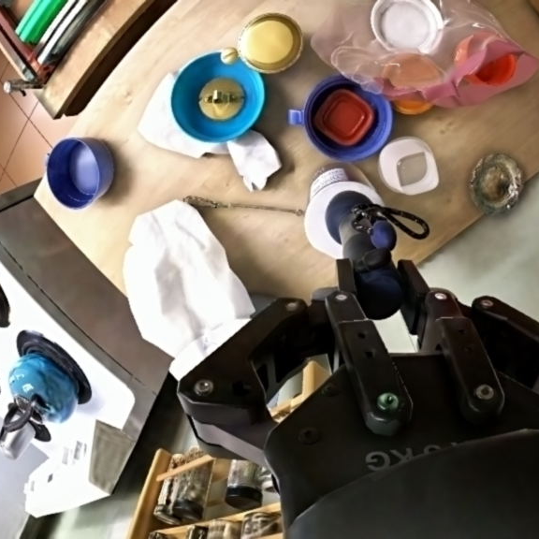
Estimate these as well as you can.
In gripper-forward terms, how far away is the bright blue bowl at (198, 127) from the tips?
Ignoring sideways offset, the bright blue bowl at (198, 127) is ahead of the fingertips along the tool axis by 0.276 metres.
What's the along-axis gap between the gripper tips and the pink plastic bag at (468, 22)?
Along the gripper's pointing direction, the pink plastic bag at (468, 22) lies ahead of the fingertips by 0.246 metres.
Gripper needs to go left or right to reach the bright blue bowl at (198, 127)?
The side of the gripper that the bright blue bowl at (198, 127) is on is the left.
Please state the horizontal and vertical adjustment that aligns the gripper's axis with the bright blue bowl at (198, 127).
The alignment correction needed for the bright blue bowl at (198, 127) in the gripper's frame is 0.176 metres left and 0.078 metres up.
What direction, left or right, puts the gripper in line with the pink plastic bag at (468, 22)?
The side of the gripper that the pink plastic bag at (468, 22) is on is the right.
